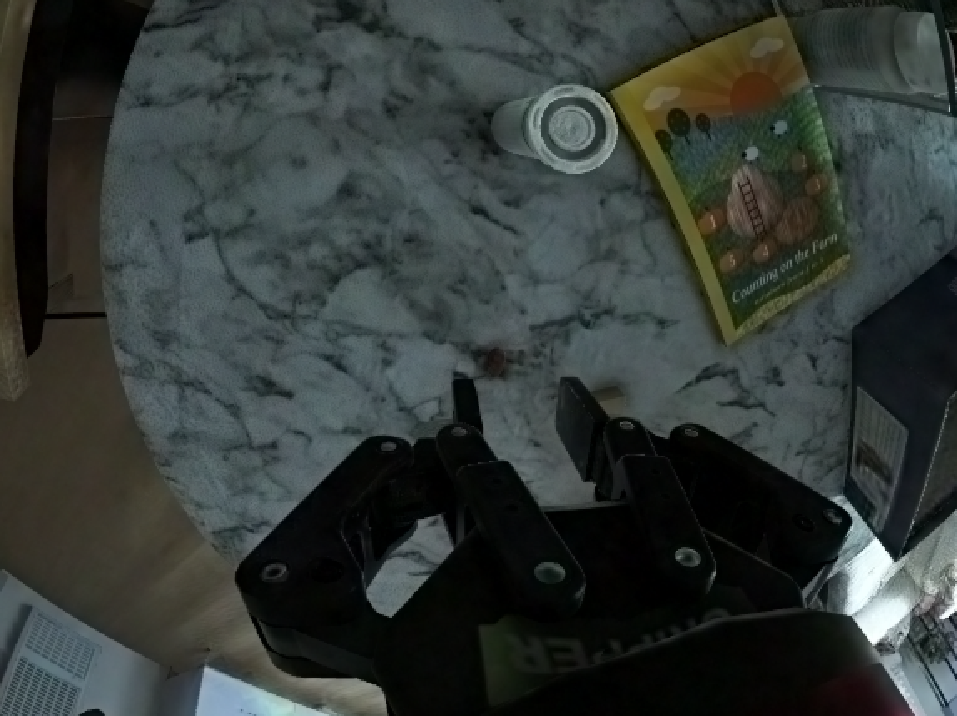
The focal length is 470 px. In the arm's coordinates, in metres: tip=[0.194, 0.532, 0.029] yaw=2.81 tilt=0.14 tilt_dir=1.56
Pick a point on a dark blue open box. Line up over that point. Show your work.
Dark blue open box: pixel (926, 349)
Going straight down, the gripper lands at: (469, 293)
Offset right in the picture ≈ 0.361 m
Offset up in the picture ≈ 0.003 m
Picture right, in the arm's axes = (cos(yaw), sin(yaw)) = (cos(2.81), sin(2.81)) = (-0.946, 0.326)
Picture up, in the arm's axes = (-sin(yaw), cos(yaw)) = (-0.326, -0.946)
Move = offset right × picture right + offset up × picture up = 0.361 × (-0.946, 0.326) + 0.003 × (-0.326, -0.946) = (-0.342, 0.115) m
Target = tip + move = (0.194, 0.532) + (-0.342, 0.115) = (-0.148, 0.647) m
Distance to move = √((-0.342)² + 0.115²) = 0.361 m
Lined up before the move (within 0.02 m)? 0.361 ≥ 0.02, so no
